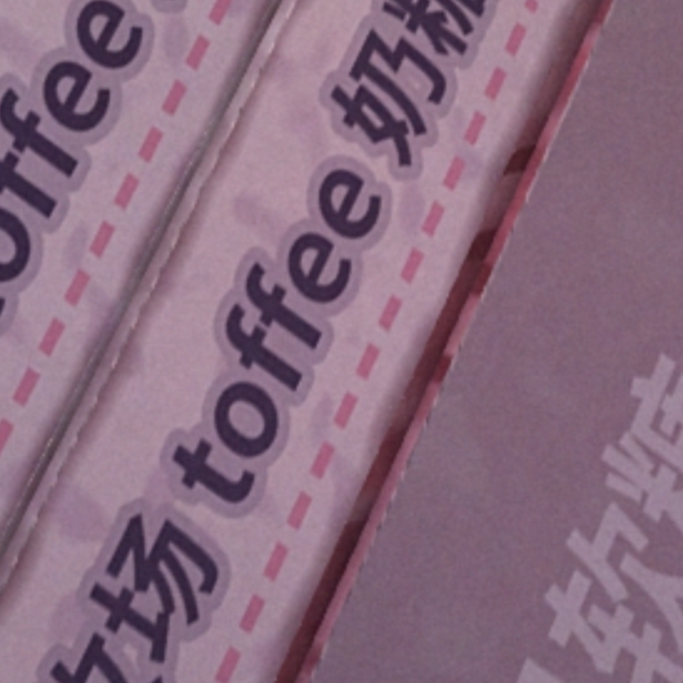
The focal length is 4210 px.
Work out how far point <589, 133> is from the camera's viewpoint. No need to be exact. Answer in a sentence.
The estimated depth of point <589, 133> from the camera is 31 cm.
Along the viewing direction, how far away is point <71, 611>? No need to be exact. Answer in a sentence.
The range from the camera to point <71, 611> is 27 cm.
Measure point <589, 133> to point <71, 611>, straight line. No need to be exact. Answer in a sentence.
The 3D distance between point <589, 133> and point <71, 611> comes to 6 cm.
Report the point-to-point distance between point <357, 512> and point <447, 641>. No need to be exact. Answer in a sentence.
A string stretched from point <357, 512> to point <447, 641> would measure 1 cm.
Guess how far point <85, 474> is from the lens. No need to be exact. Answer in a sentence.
The distance from the camera to point <85, 474> is 28 cm.
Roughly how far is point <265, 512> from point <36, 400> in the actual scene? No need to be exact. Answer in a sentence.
From point <265, 512> to point <36, 400> it is 2 cm.
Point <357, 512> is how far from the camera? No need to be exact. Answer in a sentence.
The distance from the camera to point <357, 512> is 29 cm.
